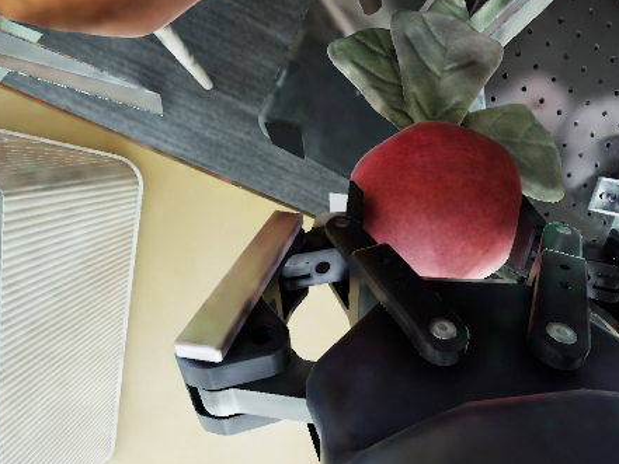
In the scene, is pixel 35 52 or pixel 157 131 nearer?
pixel 35 52

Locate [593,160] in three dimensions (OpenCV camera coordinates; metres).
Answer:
(0.328, -0.082, 0.359)

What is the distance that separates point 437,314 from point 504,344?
0.69 inches

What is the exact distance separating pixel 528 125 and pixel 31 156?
1.207 ft

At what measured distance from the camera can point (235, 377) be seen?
7.9cm

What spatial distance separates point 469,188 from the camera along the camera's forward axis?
0.404 feet

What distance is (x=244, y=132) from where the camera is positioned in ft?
3.673

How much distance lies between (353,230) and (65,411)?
14.86 inches

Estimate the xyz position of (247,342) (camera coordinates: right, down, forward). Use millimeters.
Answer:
(-12, 24, 80)

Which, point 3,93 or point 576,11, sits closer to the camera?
point 576,11

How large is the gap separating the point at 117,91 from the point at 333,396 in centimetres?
105.2

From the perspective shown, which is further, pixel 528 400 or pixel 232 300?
pixel 232 300

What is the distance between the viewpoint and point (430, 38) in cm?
18.4

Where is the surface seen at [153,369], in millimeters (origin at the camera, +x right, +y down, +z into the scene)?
(-176, 163, 452)

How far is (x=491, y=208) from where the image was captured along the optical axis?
123mm

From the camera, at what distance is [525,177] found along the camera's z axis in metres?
0.166

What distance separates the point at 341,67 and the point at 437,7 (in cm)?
19.5

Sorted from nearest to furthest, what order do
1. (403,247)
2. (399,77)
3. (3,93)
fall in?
(403,247)
(399,77)
(3,93)

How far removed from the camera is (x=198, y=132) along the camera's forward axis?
112.5 centimetres

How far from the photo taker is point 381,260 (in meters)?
0.096

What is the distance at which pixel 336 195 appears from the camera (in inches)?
7.48

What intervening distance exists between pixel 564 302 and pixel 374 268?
1.86 inches

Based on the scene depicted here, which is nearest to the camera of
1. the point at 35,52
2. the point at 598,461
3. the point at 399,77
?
the point at 598,461
